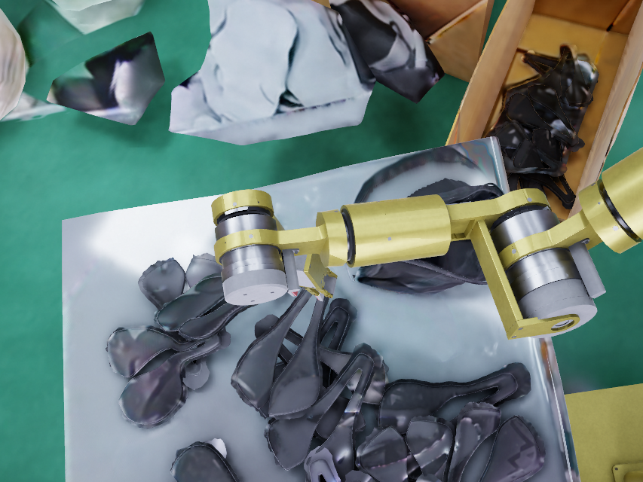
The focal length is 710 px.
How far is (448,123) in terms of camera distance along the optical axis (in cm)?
213.0

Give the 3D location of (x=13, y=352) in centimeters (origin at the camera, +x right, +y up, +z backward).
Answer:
(-92.2, -33.3, -215.6)

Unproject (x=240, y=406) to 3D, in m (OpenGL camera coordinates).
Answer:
(-0.137, -0.280, -1.206)

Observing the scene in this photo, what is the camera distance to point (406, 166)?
1.28m

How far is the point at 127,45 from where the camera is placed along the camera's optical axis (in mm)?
2227

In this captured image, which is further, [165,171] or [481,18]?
[165,171]

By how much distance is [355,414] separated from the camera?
1.13 m

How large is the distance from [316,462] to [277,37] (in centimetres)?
110.2

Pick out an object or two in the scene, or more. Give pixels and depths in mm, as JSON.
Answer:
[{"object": "saddle", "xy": [306, 385], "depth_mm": 1129}]

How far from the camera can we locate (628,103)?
60.22 inches

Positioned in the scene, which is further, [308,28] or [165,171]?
[165,171]

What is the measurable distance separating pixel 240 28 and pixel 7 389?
1.25m

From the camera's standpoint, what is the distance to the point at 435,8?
1.89 metres

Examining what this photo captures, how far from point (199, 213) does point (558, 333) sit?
76.7 centimetres

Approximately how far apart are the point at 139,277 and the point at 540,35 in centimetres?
148.5

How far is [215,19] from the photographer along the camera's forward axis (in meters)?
1.85

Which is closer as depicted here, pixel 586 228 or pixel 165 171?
pixel 586 228

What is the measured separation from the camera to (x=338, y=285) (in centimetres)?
123.8
